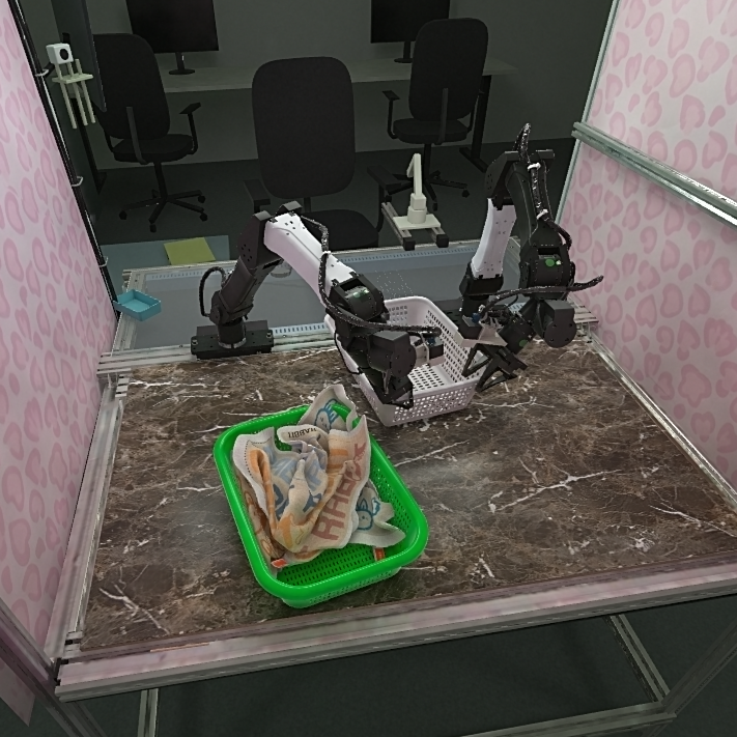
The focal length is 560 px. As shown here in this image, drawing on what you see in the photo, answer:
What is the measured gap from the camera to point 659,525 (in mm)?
966

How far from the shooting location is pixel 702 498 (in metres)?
1.019

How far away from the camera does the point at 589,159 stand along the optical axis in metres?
1.521

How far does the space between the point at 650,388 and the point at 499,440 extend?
1.452 feet

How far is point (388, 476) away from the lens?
904 millimetres

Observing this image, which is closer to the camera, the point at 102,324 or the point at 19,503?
the point at 19,503

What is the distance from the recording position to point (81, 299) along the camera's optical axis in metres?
1.258

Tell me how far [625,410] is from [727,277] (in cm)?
30.2

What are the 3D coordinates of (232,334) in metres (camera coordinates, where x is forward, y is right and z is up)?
(1.314, -0.323, 0.076)

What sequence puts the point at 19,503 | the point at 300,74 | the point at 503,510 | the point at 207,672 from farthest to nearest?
the point at 300,74
the point at 503,510
the point at 19,503
the point at 207,672

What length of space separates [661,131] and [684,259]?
0.277 meters

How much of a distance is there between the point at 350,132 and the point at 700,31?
1.775 metres

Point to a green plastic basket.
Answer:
[368,572]

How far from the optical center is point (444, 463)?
3.504ft

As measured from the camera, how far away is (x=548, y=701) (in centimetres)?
142.3

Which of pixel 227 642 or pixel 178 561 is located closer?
pixel 227 642

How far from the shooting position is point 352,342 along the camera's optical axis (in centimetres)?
94.4

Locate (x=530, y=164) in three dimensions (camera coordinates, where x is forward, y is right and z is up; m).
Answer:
(1.082, 0.286, 0.361)
